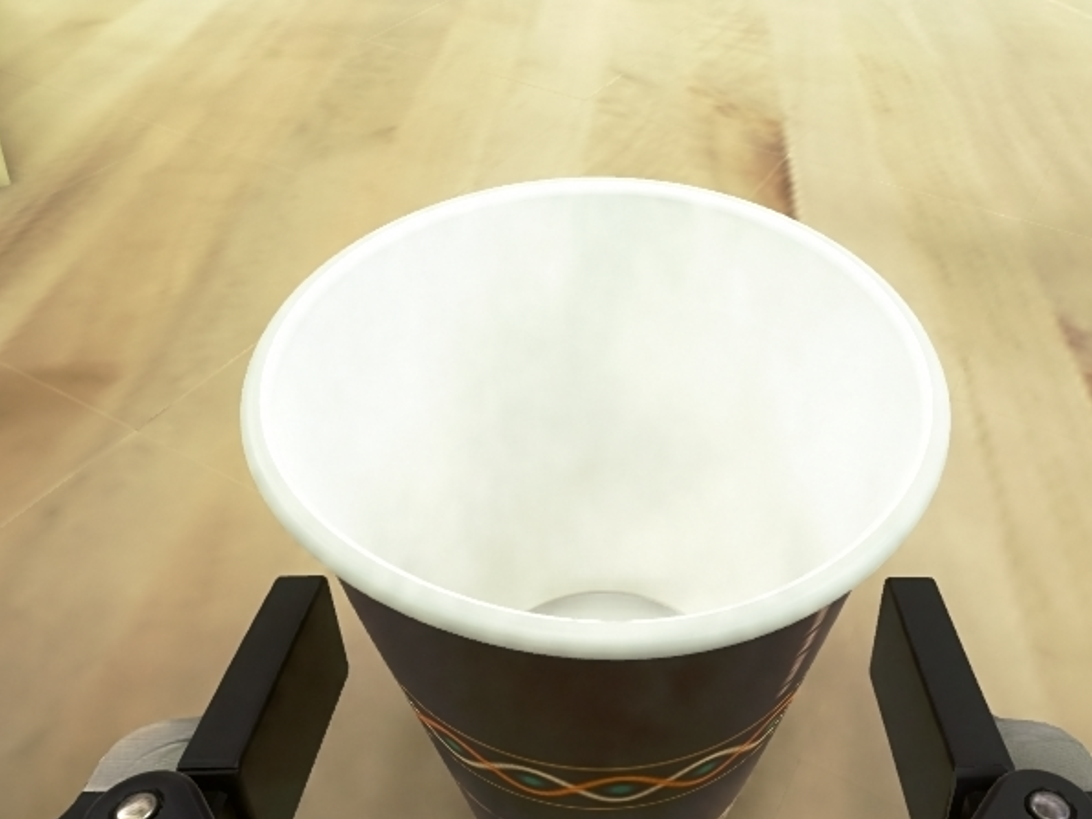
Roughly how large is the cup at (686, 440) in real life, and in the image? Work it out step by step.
True size ≈ 8.4 cm
Opposite edges: (375, 647), (901, 298)
Apparent size = √((901 - 375)² + (647 - 298)²) = 631 px
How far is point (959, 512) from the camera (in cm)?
24.1
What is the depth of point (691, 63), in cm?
44.7
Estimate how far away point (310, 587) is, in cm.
13.4
